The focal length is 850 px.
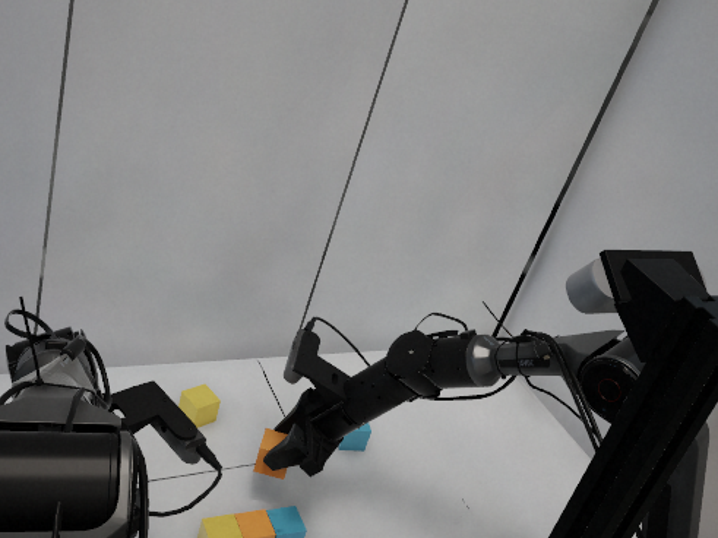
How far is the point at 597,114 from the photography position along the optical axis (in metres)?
1.33

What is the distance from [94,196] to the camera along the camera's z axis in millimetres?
1066

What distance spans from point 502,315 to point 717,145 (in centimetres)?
51.0

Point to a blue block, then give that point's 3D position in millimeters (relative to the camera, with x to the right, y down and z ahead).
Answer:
(293, 522), at (-81, 311, 1038)

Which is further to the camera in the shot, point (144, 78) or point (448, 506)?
point (448, 506)

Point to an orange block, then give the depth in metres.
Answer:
(271, 440), 1.056 metres

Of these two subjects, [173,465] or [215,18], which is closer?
[215,18]

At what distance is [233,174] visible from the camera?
1127 millimetres

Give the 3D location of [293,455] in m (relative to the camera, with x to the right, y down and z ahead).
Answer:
(-0.080, 0.227, 1.030)

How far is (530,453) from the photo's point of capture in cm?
133.7

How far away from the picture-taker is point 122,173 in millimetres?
1062

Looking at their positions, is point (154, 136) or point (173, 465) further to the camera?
point (173, 465)

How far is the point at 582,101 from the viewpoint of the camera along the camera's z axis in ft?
4.28

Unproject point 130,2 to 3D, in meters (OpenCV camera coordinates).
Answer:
(-0.252, -0.295, 0.939)

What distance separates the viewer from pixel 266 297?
1285mm

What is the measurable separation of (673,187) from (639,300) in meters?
0.84

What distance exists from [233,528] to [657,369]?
0.69m

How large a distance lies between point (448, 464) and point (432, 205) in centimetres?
39.3

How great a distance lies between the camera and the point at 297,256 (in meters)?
1.26
